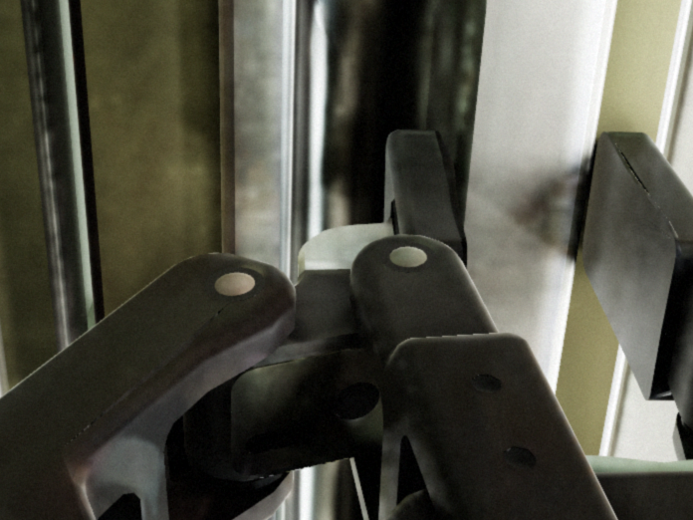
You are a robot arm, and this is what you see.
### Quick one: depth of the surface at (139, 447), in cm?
Approx. 9.7 cm.

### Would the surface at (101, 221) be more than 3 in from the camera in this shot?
Yes.

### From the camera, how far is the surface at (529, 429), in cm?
Approx. 8.8 cm.

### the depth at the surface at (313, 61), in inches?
Approx. 6.5 in.

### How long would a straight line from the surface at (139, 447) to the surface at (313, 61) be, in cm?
Approx. 8.2 cm.

